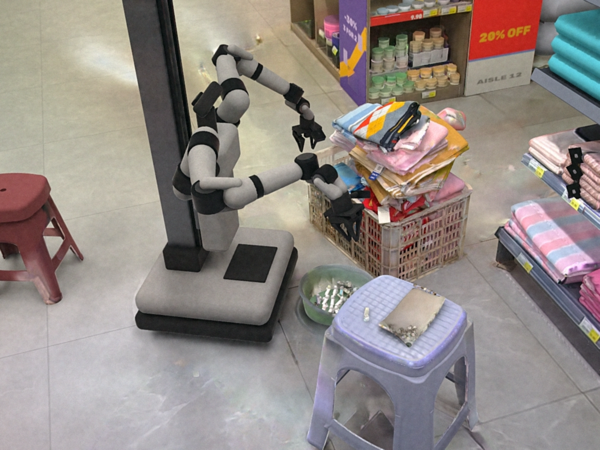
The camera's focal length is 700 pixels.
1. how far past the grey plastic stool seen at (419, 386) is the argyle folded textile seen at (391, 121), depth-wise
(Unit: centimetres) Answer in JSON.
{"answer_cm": 67}
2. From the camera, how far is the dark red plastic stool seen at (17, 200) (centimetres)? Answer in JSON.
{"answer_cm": 248}
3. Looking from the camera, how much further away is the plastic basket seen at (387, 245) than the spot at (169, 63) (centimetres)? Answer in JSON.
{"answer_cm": 47}
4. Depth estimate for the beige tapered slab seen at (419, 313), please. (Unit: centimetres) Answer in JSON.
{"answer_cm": 180}
